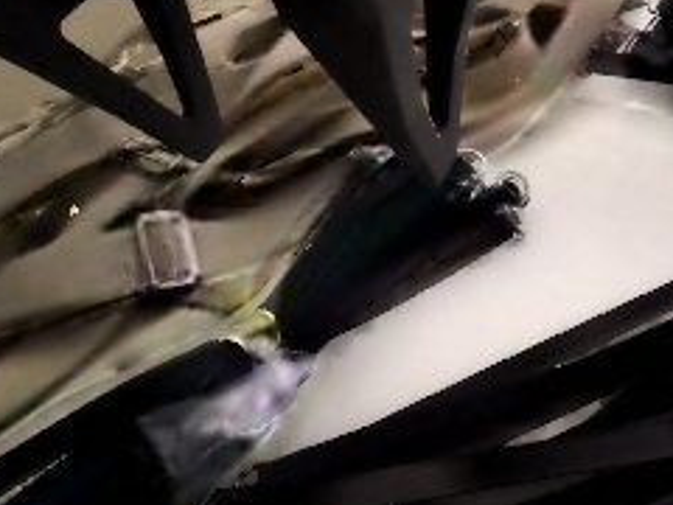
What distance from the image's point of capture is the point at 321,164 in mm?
474

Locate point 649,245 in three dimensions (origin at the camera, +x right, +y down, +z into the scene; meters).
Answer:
(0.178, -0.003, 0.340)

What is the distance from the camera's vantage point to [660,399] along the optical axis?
9.61 inches

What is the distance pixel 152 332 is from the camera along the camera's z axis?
387mm

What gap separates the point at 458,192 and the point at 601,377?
0.161 meters

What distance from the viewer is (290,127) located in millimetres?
472

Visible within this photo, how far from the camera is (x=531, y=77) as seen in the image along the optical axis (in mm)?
488

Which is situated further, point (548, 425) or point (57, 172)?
point (57, 172)

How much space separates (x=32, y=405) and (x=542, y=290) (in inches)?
11.50

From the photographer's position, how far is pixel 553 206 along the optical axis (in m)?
0.394

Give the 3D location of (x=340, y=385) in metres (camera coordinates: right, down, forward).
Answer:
(0.004, 0.069, 0.317)

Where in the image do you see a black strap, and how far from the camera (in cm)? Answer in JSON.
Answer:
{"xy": [565, 464], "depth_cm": 22.3}

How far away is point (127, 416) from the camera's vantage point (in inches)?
11.38

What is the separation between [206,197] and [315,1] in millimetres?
344

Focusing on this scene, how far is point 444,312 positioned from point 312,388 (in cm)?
8.3

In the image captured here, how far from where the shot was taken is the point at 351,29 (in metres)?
0.109
